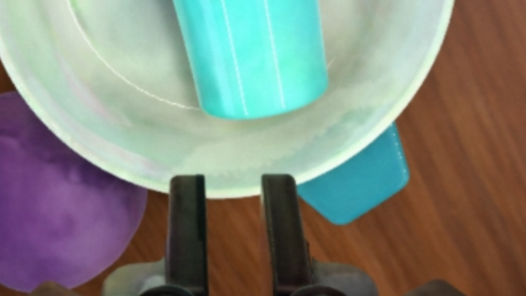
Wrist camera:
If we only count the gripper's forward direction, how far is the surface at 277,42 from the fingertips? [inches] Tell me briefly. The approach depth from the fingertips to the surface at 277,42 is about 2.7 inches.
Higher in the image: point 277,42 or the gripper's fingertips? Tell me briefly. In the image, point 277,42 appears higher than the gripper's fingertips.
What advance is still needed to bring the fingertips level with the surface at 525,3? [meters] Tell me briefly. To be level with the surface at 525,3, the gripper must still advance 0.113 meters.
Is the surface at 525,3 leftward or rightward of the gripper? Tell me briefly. To reach the surface at 525,3, the hand has to go right.
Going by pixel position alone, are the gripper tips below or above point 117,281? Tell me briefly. In the shot, the gripper tips are above point 117,281.
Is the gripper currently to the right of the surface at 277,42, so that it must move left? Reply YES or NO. NO
